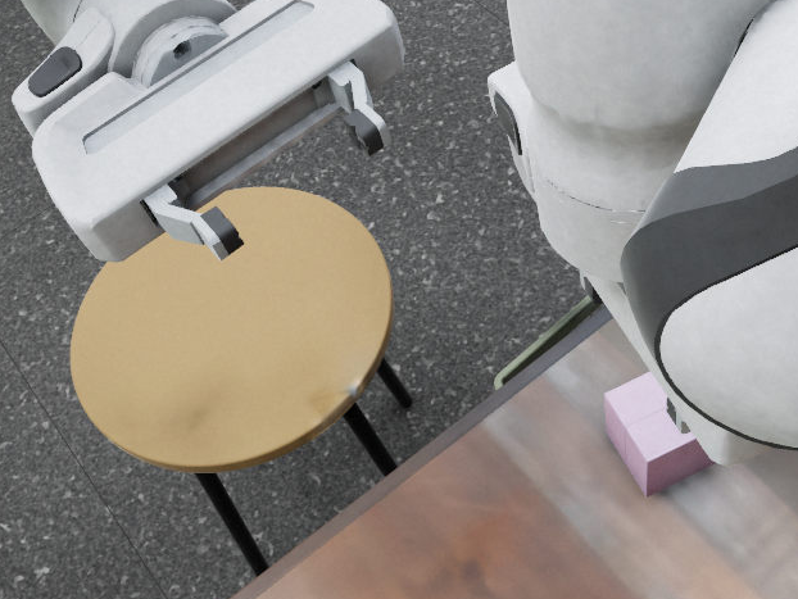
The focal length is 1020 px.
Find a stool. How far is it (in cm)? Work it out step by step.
Location: (193, 372)
Endpoints: (134, 456), (386, 260)
Size in pixels = sqrt((386 - 134)**2 + (456 - 260)**2) = 319 px
True size ~ 30.5 cm
Depth = focal length * true size / size in pixels = 1020 * 30.5 / 319 = 97.5 cm
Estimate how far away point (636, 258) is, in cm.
27.9
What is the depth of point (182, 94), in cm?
53.4
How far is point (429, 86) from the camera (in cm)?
174.9
